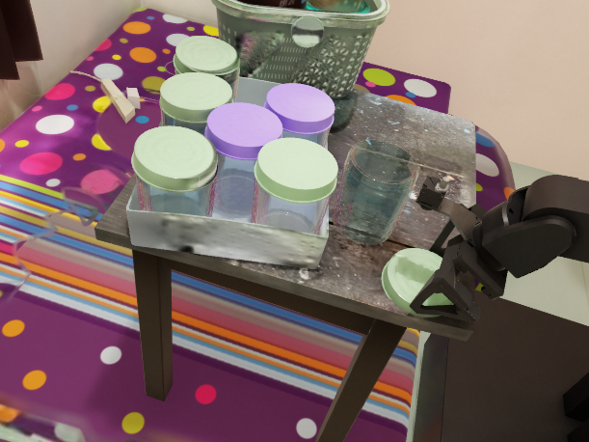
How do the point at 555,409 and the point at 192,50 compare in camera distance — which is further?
the point at 555,409

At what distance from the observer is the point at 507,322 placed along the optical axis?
126.0 centimetres

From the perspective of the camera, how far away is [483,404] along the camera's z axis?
3.583ft

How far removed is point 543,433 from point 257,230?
85.1cm

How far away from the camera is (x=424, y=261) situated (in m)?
0.652

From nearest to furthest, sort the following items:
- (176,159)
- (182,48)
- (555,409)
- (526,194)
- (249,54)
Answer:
(526,194)
(176,159)
(182,48)
(249,54)
(555,409)

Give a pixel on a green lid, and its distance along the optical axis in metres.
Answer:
(297, 175), 0.565 metres

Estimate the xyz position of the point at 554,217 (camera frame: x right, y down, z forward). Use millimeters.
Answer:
(244, -3, 478)

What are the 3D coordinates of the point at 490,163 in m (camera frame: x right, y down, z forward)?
(0.658, -0.193, 1.716)

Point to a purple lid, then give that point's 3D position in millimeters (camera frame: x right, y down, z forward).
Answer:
[292, 99], at (-3, -162, 683)

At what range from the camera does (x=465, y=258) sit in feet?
1.751

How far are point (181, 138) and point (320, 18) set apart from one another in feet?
1.113

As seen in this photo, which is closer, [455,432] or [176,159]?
[176,159]

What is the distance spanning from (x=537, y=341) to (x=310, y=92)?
904 millimetres

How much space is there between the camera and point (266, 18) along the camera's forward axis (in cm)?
78.0

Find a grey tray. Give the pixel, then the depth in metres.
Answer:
(229, 244), 0.614 metres

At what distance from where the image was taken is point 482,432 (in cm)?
104.7

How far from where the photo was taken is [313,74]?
34.80 inches

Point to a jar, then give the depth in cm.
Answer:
[187, 204], 57.8 cm

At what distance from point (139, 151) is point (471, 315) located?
15.78 inches

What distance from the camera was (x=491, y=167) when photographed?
1.701 metres
